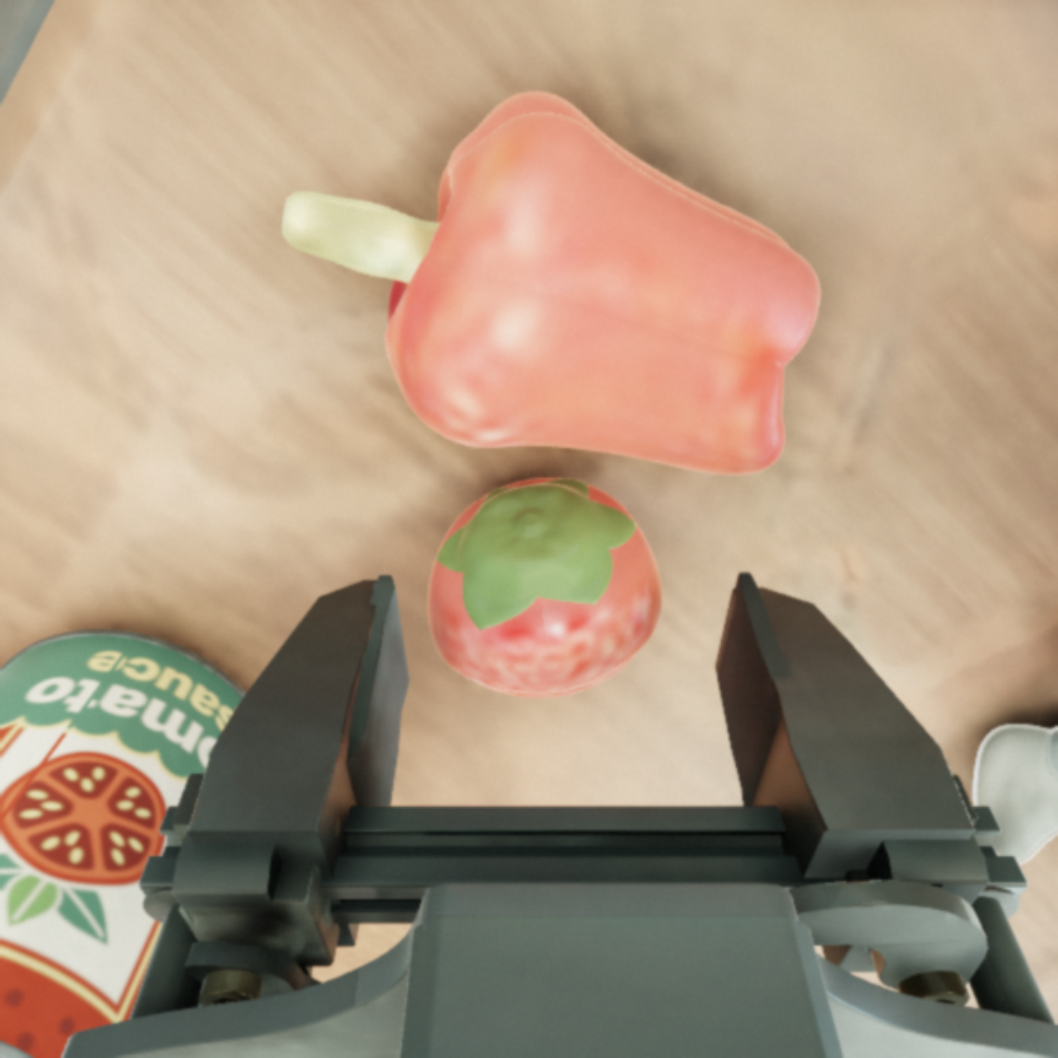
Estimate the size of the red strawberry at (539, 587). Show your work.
Actual span ≈ 3.8 cm
Endpoints: (428, 587), (660, 587)
Span in the image = 660 − 428 = 232 px
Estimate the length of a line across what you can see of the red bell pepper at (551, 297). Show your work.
Actual span ≈ 4.2 cm
Endpoints: (460, 442), (639, 159)
Span in the image = √((639 − 460)² + (442 − 159)²) = 335 px
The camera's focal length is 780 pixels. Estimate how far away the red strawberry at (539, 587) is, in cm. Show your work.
Depth = focal length × actual span ÷ span in the image = 780 × 3.8 ÷ 232 = 12.8 cm
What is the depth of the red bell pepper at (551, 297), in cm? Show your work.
Depth = focal length × actual span ÷ span in the image = 780 × 4.2 ÷ 335 = 9.8 cm
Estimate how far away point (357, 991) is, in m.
0.065
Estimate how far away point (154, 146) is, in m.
0.125
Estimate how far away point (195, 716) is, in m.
0.156
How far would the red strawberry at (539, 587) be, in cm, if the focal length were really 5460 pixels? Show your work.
Depth = focal length × actual span ÷ span in the image = 5460 × 3.8 ÷ 232 = 89.4 cm
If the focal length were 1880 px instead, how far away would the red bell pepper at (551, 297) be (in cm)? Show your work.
Depth = focal length × actual span ÷ span in the image = 1880 × 4.2 ÷ 335 = 23.6 cm
